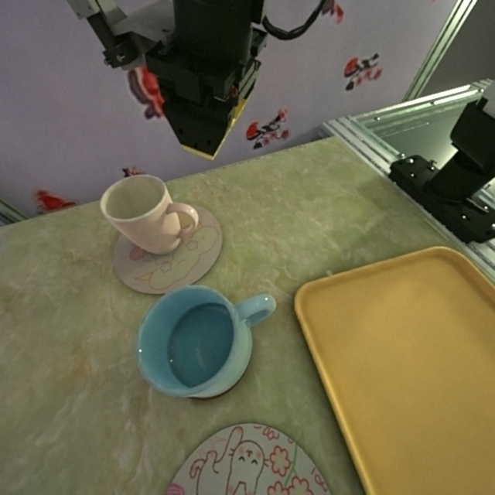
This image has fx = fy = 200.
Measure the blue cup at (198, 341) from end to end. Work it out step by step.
Physical span ≈ 11.1 cm
Endpoints: (137, 333), (251, 349)
Span in the image = √((251 - 137)² + (349 - 333)²) = 115 px
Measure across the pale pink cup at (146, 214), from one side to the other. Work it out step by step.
Physical span ≈ 8.0 cm
Endpoints: (126, 237), (167, 191)
Span in the image = √((167 - 126)² + (237 - 191)²) = 62 px
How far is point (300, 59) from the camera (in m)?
0.391
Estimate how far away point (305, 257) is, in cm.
32.0
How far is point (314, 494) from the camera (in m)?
0.188
